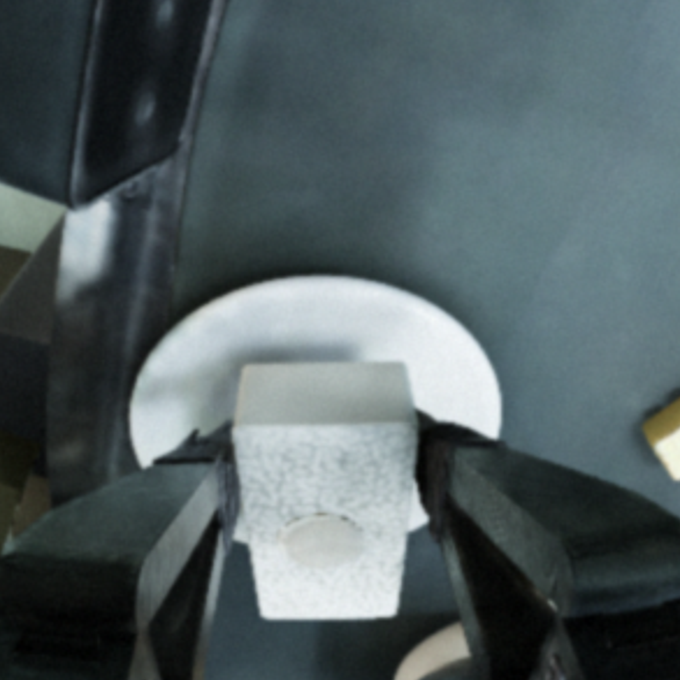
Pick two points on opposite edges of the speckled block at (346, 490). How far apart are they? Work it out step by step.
Physical size ≈ 3.6 cm
Edge pixels: (241, 490), (413, 490)
Apparent size = 413 - 241 = 172 px
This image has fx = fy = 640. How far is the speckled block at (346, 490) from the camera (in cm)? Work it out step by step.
Distance from the camera = focal length * physical size / apparent size = 640 * 3.6 / 172 = 13.4 cm
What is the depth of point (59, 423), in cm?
18.0
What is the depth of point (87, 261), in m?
0.149
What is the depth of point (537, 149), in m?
0.133
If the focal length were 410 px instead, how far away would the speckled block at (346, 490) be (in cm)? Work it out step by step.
Distance from the camera = focal length * physical size / apparent size = 410 * 3.6 / 172 = 8.6 cm
